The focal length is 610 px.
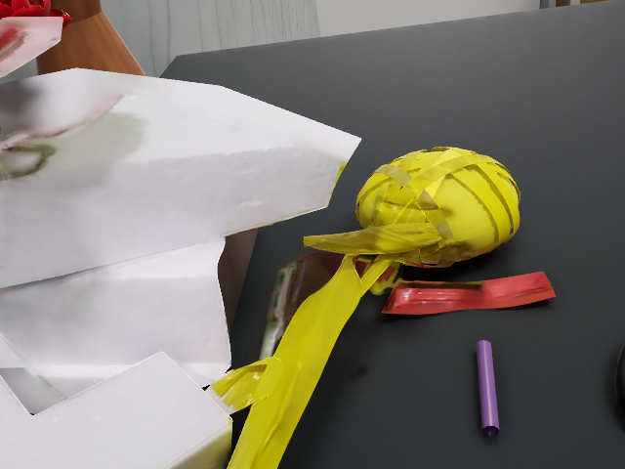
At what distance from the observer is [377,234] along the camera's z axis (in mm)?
317

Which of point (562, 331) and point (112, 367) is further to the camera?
point (562, 331)

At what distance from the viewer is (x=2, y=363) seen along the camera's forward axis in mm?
250

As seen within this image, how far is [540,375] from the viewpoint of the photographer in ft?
0.920

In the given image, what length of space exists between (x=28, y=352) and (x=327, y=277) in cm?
17.0

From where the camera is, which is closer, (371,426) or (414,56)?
(371,426)

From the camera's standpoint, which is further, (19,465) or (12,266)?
(12,266)

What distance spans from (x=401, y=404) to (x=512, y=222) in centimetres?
12.5

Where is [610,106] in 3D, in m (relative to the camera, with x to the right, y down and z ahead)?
(0.241, -0.103, 0.492)

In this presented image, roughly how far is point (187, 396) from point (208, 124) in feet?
0.379

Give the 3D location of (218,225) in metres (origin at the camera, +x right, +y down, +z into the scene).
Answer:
(-0.039, -0.004, 0.252)

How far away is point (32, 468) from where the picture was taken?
7.58 inches

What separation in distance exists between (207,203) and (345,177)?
0.226 meters

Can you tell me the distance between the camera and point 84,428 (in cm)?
20.6

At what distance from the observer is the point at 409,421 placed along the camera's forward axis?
0.270 m

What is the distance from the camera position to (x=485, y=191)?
33.1 centimetres

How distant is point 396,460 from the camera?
255mm

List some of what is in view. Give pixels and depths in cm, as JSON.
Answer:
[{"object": "red strip", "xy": [481, 298], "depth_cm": 32.6}, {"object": "yellow ribbon", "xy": [385, 259], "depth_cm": 31.5}]
